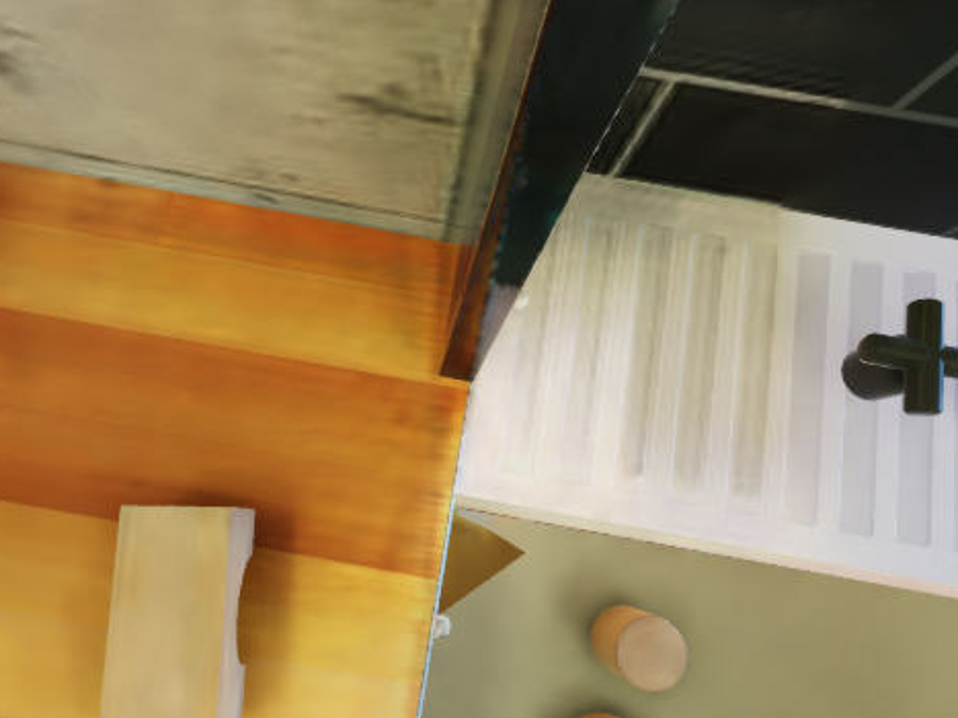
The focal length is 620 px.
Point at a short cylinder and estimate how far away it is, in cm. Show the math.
Position in the image: (653, 649)
Edges: (623, 678), (654, 615)
Apparent size = √((654 - 623)² + (678 - 615)²) = 70 px
Real size ≈ 2.7 cm
Distance = focal length · real size / apparent size = 620 · 2.7 / 70 = 23.9 cm
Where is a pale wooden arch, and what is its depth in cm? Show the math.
Position in the image: (150, 661)
Edges: (108, 627), (235, 635)
Apparent size = √((235 - 108)² + (635 - 627)²) = 127 px
Real size ≈ 3.1 cm
Distance = focal length · real size / apparent size = 620 · 3.1 / 127 = 15.1 cm
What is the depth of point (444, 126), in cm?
14.9
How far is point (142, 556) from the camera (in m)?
0.159
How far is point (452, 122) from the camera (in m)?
0.147
